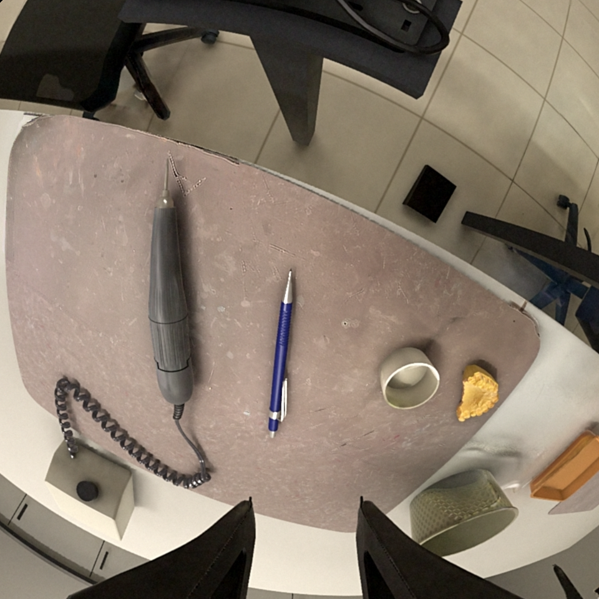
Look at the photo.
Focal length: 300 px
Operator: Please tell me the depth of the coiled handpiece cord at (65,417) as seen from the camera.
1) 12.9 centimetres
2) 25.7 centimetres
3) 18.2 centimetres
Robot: 2
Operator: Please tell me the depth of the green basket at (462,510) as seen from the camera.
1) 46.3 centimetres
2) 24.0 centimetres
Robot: 2
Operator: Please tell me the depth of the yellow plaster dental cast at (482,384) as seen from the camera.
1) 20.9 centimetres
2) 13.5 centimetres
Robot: 1
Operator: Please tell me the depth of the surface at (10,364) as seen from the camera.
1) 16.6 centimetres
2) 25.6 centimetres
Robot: 2
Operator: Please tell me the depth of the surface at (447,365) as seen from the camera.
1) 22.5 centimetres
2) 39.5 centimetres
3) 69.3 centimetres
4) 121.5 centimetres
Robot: 1
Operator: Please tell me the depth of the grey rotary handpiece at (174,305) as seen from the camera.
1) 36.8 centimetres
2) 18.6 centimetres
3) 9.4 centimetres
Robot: 2
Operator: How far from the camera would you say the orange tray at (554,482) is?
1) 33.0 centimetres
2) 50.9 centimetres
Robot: 1
